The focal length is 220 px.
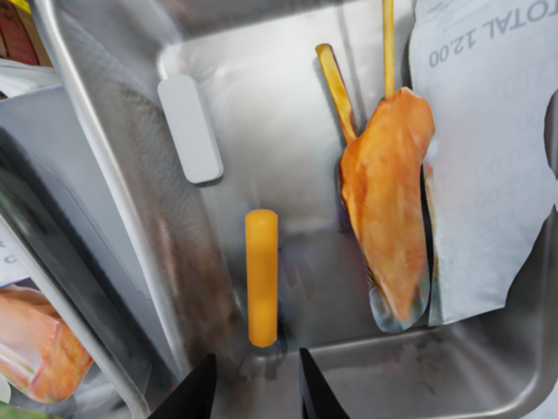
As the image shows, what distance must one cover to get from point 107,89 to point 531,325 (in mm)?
241

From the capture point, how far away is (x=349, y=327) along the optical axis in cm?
17.0

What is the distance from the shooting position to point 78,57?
8.9 centimetres

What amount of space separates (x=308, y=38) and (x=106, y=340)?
0.225 metres

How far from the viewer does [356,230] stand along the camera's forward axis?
0.432 feet

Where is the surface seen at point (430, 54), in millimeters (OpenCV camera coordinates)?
(76, -78, 110)

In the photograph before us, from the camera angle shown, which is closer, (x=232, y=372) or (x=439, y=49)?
(x=439, y=49)

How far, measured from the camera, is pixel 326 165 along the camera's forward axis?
0.140 m

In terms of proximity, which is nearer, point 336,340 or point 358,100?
point 358,100

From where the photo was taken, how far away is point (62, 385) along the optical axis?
0.150 meters

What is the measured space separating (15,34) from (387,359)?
1.476m

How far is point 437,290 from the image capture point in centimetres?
15.4

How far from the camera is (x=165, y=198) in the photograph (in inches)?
4.69

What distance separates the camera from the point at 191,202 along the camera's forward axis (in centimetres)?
13.6

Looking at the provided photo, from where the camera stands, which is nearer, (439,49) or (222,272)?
(439,49)

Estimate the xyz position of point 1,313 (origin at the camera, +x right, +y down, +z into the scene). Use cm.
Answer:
(-16.6, 6.2, 13.0)

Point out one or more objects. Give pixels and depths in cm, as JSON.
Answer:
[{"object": "sausage", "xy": [262, 222], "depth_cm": 12.7}, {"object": "light grey block", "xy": [184, 119], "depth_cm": 12.2}, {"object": "skewered chicken", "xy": [389, 208], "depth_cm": 12.4}, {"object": "skewer", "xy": [389, 28], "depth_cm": 9.3}]

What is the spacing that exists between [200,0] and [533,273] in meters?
0.213
